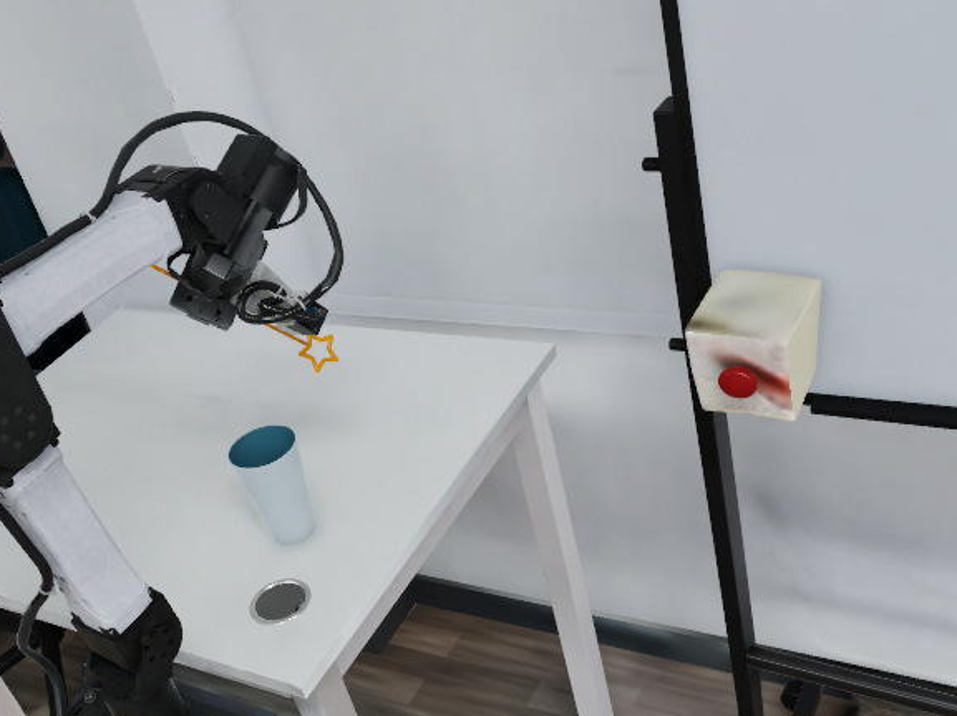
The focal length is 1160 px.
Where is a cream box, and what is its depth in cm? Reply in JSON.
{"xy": [768, 343], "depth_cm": 103.4}
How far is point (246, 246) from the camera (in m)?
1.042
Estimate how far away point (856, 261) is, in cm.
105.0
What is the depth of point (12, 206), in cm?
194.4
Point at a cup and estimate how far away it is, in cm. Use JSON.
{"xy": [276, 468], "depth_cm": 124.3}
